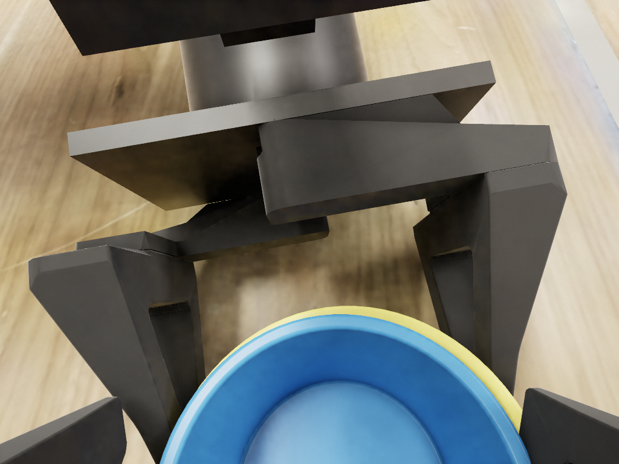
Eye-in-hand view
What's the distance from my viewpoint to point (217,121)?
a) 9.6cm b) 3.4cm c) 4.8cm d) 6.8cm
a) 9.6cm

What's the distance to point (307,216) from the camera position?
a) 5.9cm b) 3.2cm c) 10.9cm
c) 10.9cm

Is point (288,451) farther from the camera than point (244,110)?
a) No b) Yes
b) Yes

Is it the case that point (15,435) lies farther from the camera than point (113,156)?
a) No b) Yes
b) Yes

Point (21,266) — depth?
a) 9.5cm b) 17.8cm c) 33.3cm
b) 17.8cm

